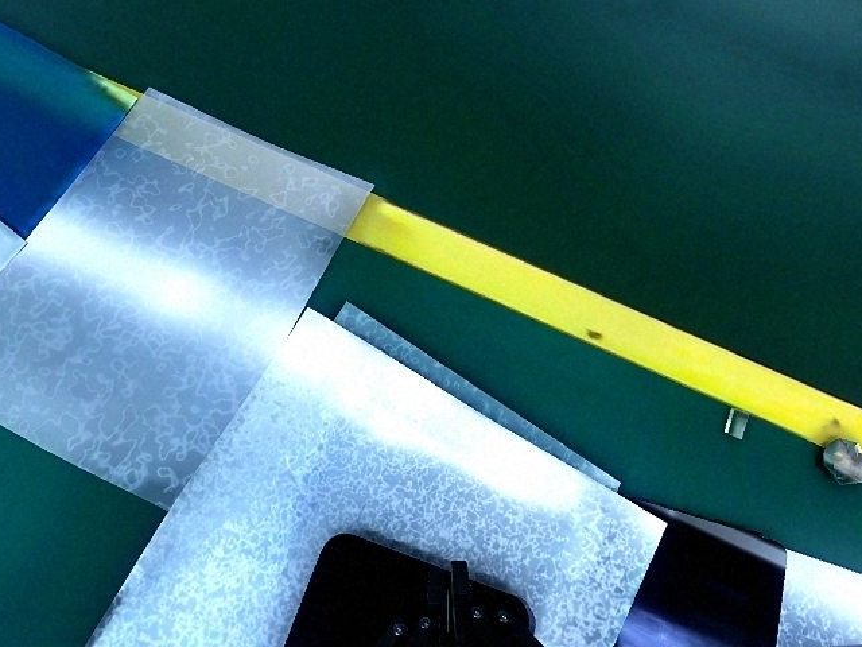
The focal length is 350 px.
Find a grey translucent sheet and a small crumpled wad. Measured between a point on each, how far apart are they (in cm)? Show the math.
Grey translucent sheet: pixel (138, 402), depth: about 23.3 cm
Small crumpled wad: pixel (850, 461), depth: about 23.9 cm
Gap in the image plane: about 48.7 cm
Depth gap = 23.9 - 23.3 = 0.6 cm
Straight-line distance = sqrt(gap in the image plane^2 + depth gap^2) = sqrt(48.7^2 + 0.6^2) = 48.7 cm
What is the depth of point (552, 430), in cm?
24.6
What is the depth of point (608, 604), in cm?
20.4
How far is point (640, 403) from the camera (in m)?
0.25
